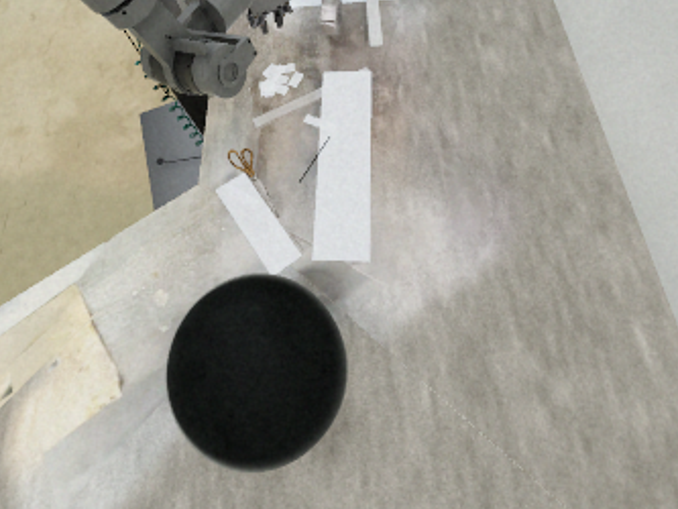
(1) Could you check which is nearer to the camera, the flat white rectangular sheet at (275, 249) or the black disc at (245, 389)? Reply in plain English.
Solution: Looks like the black disc.
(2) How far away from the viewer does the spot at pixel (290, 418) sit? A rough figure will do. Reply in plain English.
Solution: About 72 cm.
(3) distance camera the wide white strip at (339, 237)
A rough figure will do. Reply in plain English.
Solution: The depth is 92 cm.
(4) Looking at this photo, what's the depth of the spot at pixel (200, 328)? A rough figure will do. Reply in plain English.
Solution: Looks like 76 cm.
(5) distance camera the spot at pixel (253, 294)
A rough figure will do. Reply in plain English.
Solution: Looks like 78 cm.
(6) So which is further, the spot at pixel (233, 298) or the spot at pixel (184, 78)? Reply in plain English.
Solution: Probably the spot at pixel (233, 298).
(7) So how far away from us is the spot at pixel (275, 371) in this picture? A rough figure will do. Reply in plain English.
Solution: It's about 73 cm away.
